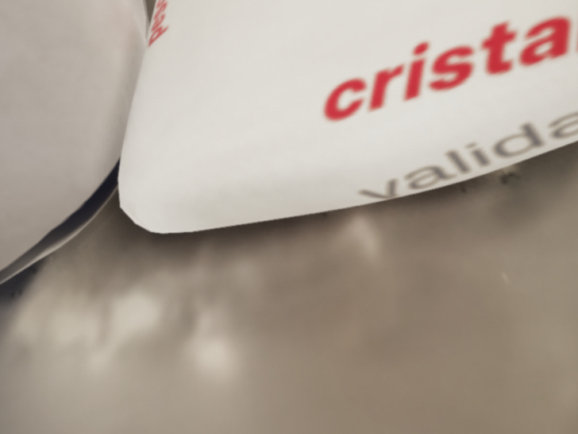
Tell me the distance between the camera and point x=202, y=156. Reply in plain English. I'd estimate 149 mm.
Please report the distance between the lens and point x=197, y=228. Reply in plain English. Estimated at 165 mm.
In this photo, does point x=32, y=167 lie less than 68 mm from the point the shot was taken from? no
